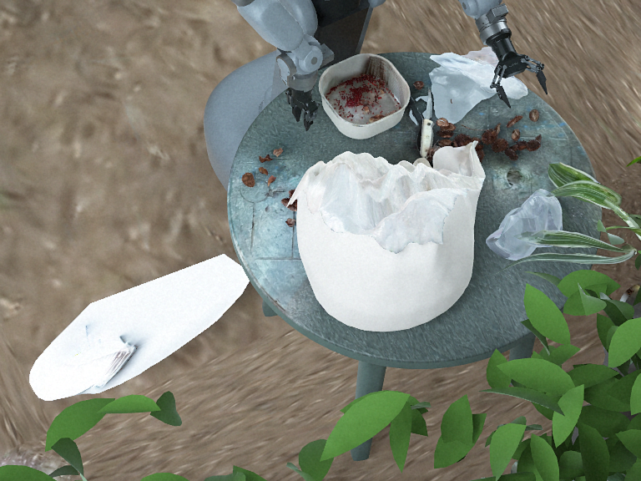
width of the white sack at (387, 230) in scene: 42 cm.
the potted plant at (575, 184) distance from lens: 403 cm.
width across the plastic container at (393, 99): 22 cm.
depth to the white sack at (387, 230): 370 cm.
